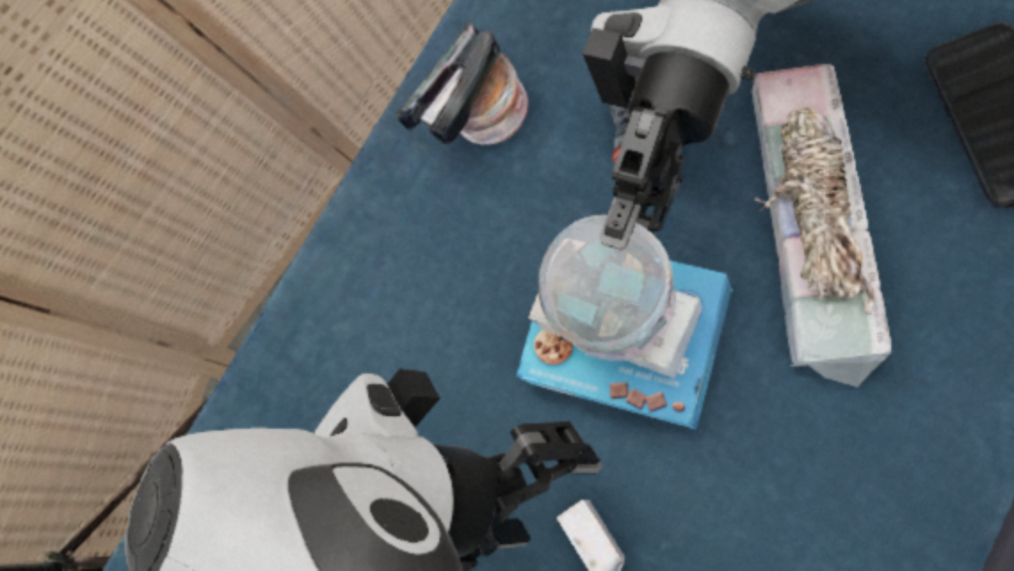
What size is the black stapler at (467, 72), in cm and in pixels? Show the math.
Real size ≈ 11.2 cm
Opposite edges: (426, 126), (496, 37)
Size in pixels = √((496 − 426)² + (126 − 37)²) = 113 px
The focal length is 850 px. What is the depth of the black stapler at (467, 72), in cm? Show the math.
Depth = focal length × real size / size in pixels = 850 × 11.2 / 113 = 84.2 cm
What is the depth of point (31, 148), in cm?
115.3
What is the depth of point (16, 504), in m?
1.339
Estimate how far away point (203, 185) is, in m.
1.444
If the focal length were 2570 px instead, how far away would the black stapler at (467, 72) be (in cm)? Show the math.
Depth = focal length × real size / size in pixels = 2570 × 11.2 / 113 = 254.7 cm
